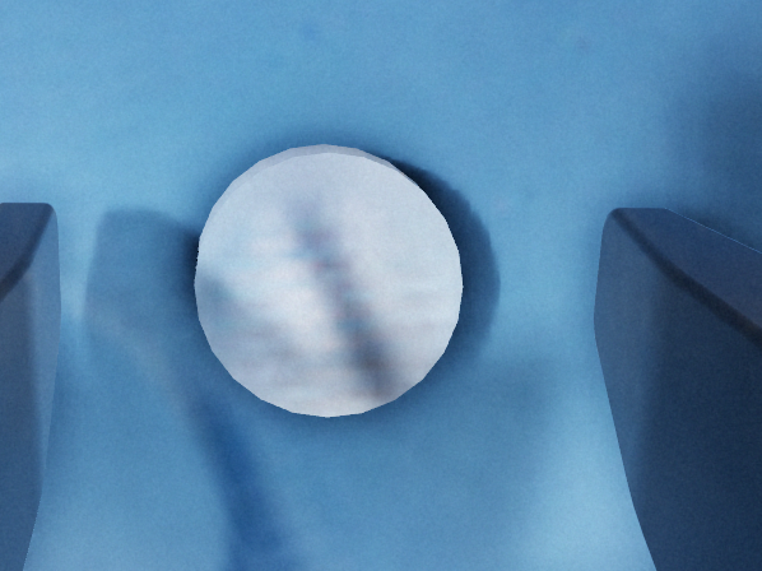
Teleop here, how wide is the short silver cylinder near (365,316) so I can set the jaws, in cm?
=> Just about 2.0 cm.
